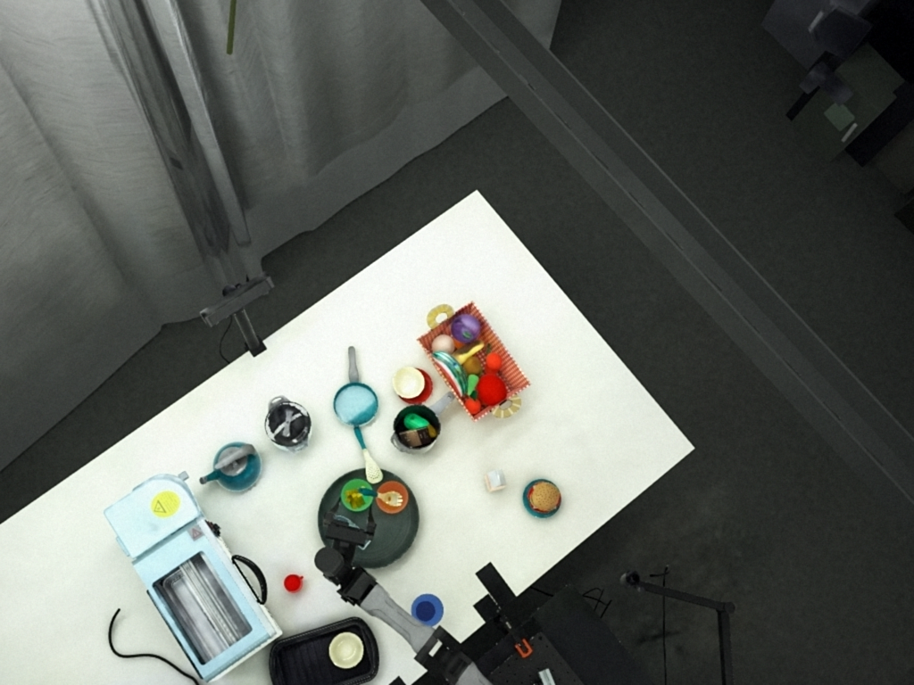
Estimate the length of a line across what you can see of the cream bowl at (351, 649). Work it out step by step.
Actual size ≈ 8.1 cm
Opposite edges: (346, 632), (346, 668)
Size in pixels = 668 - 632 = 36 px
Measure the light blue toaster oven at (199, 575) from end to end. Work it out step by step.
Actual size ≈ 46.2 cm
Opposite edges: (141, 482), (250, 656)
Size in pixels = √((250 - 141)² + (656 - 482)²) = 205 px
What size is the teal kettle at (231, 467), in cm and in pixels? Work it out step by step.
Actual size ≈ 12.0 cm
Opposite edges: (227, 489), (237, 441)
Size in pixels = √((237 - 227)² + (489 - 441)²) = 49 px
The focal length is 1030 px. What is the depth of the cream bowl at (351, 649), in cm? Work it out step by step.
Depth = focal length × actual size / size in pixels = 1030 × 8.1 / 36 = 231.8 cm
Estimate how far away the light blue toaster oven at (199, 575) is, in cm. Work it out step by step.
Depth = focal length × actual size / size in pixels = 1030 × 46.2 / 205 = 232.1 cm
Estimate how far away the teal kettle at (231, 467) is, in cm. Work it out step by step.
Depth = focal length × actual size / size in pixels = 1030 × 12.0 / 49 = 252.2 cm
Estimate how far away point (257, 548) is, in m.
2.529
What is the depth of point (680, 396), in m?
3.544
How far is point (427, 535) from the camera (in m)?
2.572
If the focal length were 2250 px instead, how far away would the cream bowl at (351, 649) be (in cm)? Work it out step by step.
Depth = focal length × actual size / size in pixels = 2250 × 8.1 / 36 = 506.2 cm
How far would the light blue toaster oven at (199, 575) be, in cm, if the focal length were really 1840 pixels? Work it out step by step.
Depth = focal length × actual size / size in pixels = 1840 × 46.2 / 205 = 414.7 cm
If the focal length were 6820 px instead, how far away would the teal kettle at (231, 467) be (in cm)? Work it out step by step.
Depth = focal length × actual size / size in pixels = 6820 × 12.0 / 49 = 1670.2 cm
